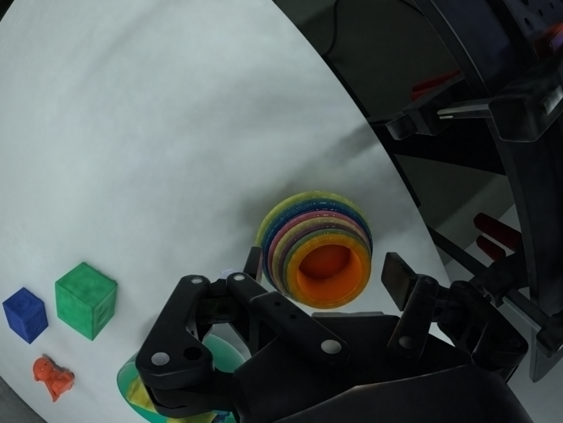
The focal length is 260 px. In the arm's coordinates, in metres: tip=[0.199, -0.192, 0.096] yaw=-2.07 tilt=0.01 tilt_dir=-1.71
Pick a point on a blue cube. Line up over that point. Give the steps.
Blue cube: at (29, 308)
Spot straight below the gripper: (321, 252)
Error right in the picture: about -0.385 m
Error up in the picture: about -0.145 m
Picture right, in the arm's axes = (cos(yaw), sin(yaw)) = (cos(-2.07), sin(-2.07)) = (-0.479, -0.878)
Picture up, in the arm's axes = (-sin(yaw), cos(yaw)) = (0.878, -0.479)
Move = error right * picture right + error up * picture up = -0.385 * (-0.479, -0.878) + (-0.145) * (0.878, -0.479) = (0.057, 0.407) m
Target = tip + move = (0.199, -0.192) + (0.057, 0.407) = (0.256, 0.215) m
Length of the move = sqrt(0.057^2 + 0.407^2) = 0.411 m
Lined up before the move (within 0.02 m)? 0.411 >= 0.02, so no
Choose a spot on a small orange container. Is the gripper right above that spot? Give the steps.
Small orange container: at (343, 260)
Spot straight below the gripper: (321, 252)
Error right in the picture: about 0.017 m
Error up in the picture: about -0.006 m
Picture right, in the arm's axes = (cos(yaw), sin(yaw)) = (cos(-2.07), sin(-2.07)) = (-0.479, -0.878)
Picture up, in the arm's axes = (-sin(yaw), cos(yaw)) = (0.878, -0.479)
Move = error right * picture right + error up * picture up = 0.017 * (-0.479, -0.878) + (-0.006) * (0.878, -0.479) = (-0.013, -0.012) m
Target = tip + move = (0.199, -0.192) + (-0.013, -0.012) = (0.186, -0.204) m
Length of the move = sqrt((-0.013)^2 + (-0.012)^2) = 0.018 m
Lined up (within 0.02 m)? 0.018 < 0.02, so yes
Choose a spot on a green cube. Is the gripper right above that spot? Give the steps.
Green cube: at (91, 293)
Spot straight below the gripper: (321, 252)
Error right in the picture: about -0.218 m
Error up in the picture: about -0.074 m
Picture right, in the arm's axes = (cos(yaw), sin(yaw)) = (cos(-2.07), sin(-2.07)) = (-0.479, -0.878)
Picture up, in the arm's axes = (-sin(yaw), cos(yaw)) = (0.878, -0.479)
Move = error right * picture right + error up * picture up = -0.218 * (-0.479, -0.878) + (-0.074) * (0.878, -0.479) = (0.039, 0.227) m
Target = tip + move = (0.199, -0.192) + (0.039, 0.227) = (0.238, 0.035) m
Length of the move = sqrt(0.039^2 + 0.227^2) = 0.230 m
Lined up (within 0.02 m)? 0.230 >= 0.02, so no
